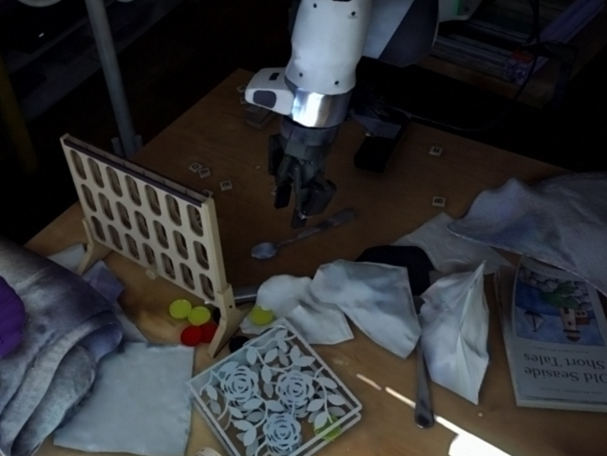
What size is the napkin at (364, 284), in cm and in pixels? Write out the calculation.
Real size ≈ 14.2 cm
Opposite edges: (333, 261), (420, 326)
Apparent size = √((420 - 333)² + (326 - 261)²) = 109 px
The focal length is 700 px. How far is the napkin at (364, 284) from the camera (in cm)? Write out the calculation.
Depth = focal length · real size / apparent size = 700 · 14.2 / 109 = 91.2 cm
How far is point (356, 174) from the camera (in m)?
1.184
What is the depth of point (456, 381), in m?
0.857
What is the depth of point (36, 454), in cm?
86.9
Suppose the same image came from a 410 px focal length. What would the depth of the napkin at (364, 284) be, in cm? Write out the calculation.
Depth = focal length · real size / apparent size = 410 · 14.2 / 109 = 53.4 cm
